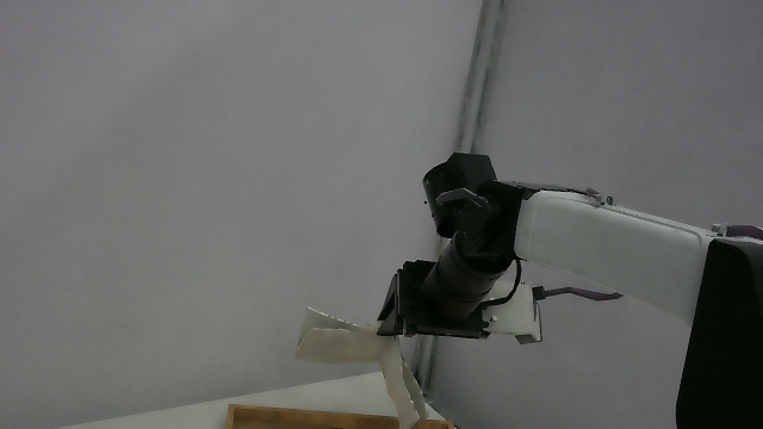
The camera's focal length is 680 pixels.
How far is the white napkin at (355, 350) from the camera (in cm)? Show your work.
Real span ≈ 16.0 cm
Endpoints: (305, 317), (423, 395)
Apparent span = √((423 - 305)² + (395 - 317)²) = 141 px
Distance = focal length × real span / apparent span = 680 × 16.0 / 141 = 77.2 cm
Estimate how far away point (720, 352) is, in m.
0.350
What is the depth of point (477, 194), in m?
0.572
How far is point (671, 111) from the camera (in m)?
0.724
